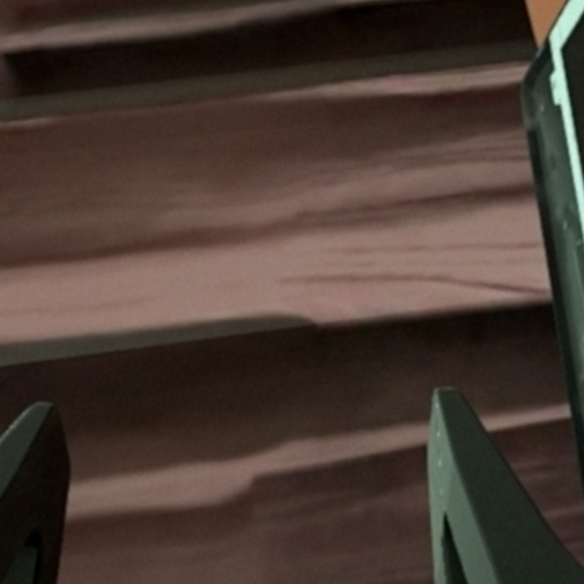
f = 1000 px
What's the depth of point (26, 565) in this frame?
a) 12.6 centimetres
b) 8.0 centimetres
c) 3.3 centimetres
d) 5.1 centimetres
a
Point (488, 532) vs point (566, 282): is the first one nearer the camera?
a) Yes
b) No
a
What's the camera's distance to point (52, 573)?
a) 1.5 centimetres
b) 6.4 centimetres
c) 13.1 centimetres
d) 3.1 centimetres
c
